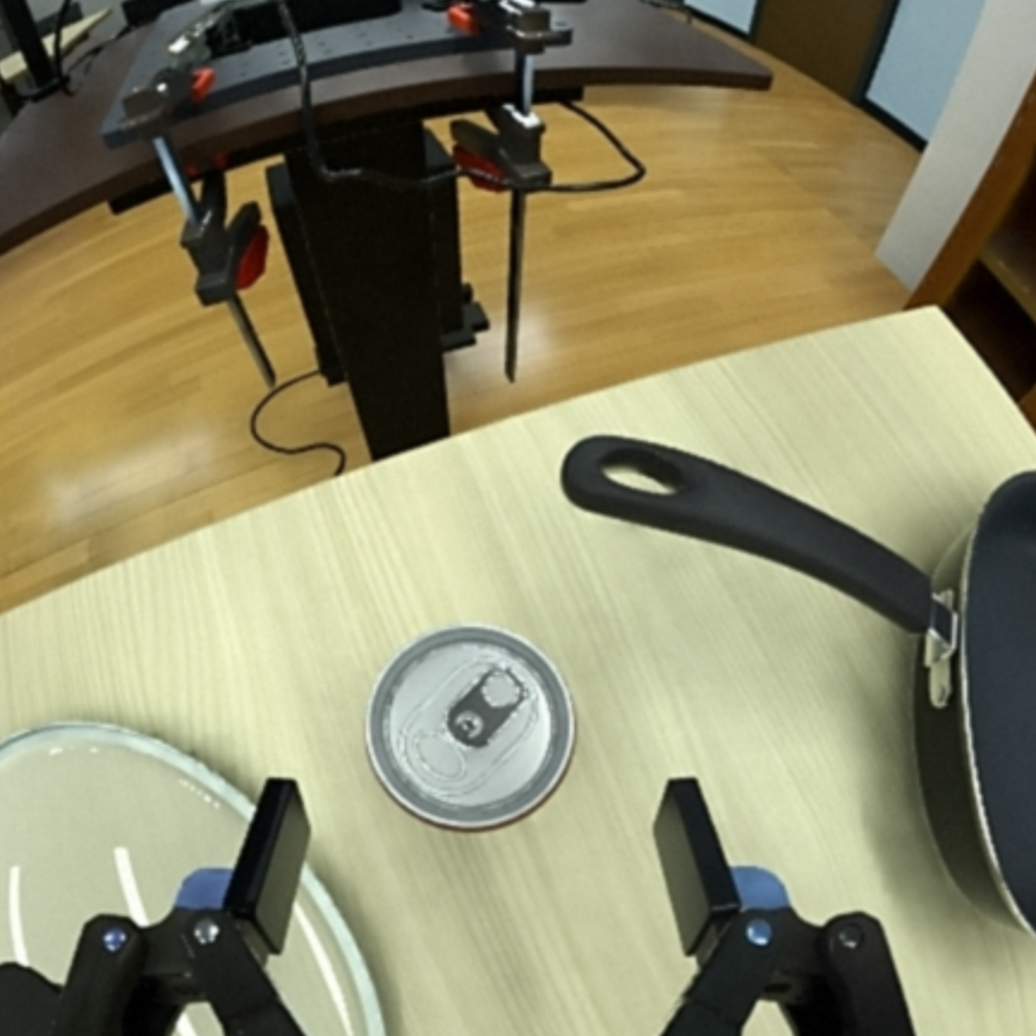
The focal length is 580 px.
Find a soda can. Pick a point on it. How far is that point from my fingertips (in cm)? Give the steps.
Where the fingertips would meet: at (479, 770), depth ≈ 13.7 cm
Soda can: at (429, 728), depth ≈ 14.3 cm
Ahead = object depth - fingertip depth = 14.3 - 13.7 = 0.6 cm
Right of the fingertips ≈ -1.3 cm
Down from the fingertips ≈ -0.9 cm
Straight-line distance = √(ahead² + right² + down²) = √(0.6² + (-1.3)² + (-0.9)²) = 1.7 cm
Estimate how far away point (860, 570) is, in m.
0.178
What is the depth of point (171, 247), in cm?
153.8
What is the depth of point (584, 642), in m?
0.255
